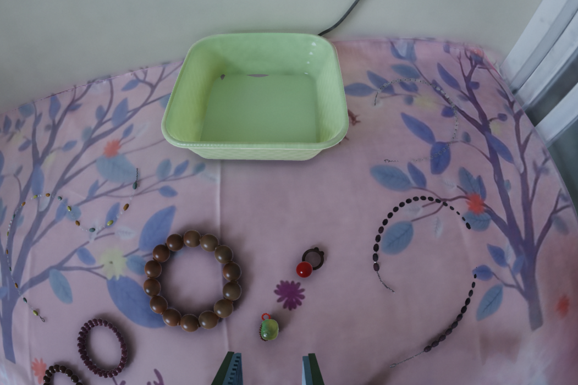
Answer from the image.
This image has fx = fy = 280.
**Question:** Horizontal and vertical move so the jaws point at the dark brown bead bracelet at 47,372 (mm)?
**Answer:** left 238, down 94

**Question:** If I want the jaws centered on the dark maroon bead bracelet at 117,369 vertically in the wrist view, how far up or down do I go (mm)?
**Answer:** down 65

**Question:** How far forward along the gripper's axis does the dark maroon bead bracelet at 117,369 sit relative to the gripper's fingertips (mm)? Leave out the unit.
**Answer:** 61

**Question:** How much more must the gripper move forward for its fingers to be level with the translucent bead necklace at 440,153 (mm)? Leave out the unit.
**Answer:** 155

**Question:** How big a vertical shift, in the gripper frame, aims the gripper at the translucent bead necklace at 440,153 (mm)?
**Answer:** up 146

